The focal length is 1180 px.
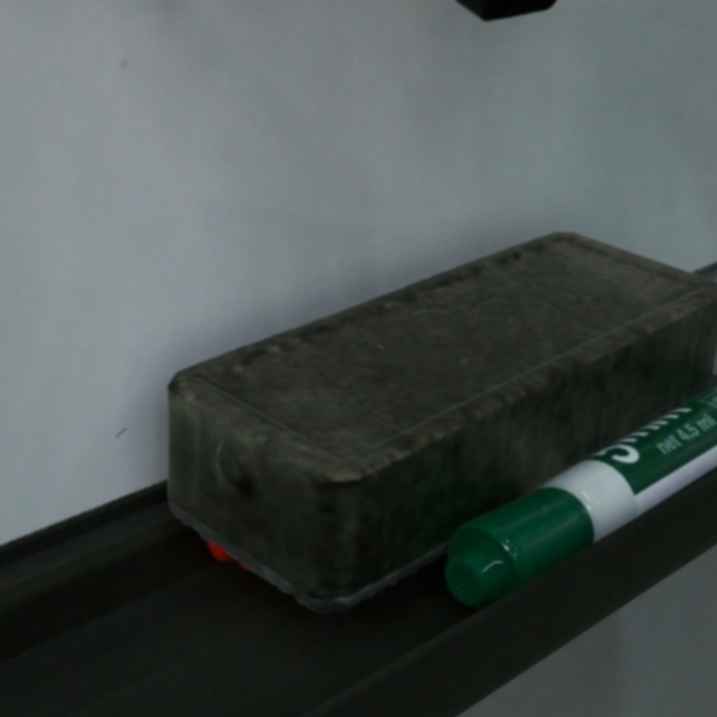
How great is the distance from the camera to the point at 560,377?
230 millimetres

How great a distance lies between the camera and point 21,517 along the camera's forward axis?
0.221 metres

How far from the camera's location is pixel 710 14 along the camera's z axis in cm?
34.1

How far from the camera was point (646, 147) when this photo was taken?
335 millimetres

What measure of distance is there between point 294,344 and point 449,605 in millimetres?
60

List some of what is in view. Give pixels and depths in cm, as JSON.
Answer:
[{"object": "whiteboard eraser", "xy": [414, 427], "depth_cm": 20.9}]

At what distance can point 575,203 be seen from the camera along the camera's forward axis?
318 millimetres

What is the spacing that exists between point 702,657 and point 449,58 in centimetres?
25.6

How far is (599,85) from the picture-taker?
313mm

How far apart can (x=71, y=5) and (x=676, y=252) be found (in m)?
0.213

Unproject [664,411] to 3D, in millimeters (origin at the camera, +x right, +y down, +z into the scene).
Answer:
(68, 12, 265)

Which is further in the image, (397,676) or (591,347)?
(591,347)

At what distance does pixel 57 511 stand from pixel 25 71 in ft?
0.269

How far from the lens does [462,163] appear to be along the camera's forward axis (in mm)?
284

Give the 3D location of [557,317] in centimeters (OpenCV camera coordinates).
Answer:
(4.3, -0.9, 25.4)

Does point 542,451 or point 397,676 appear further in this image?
point 542,451

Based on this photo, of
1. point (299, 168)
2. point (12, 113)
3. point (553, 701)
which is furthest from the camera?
point (553, 701)

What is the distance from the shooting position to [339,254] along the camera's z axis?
263 millimetres
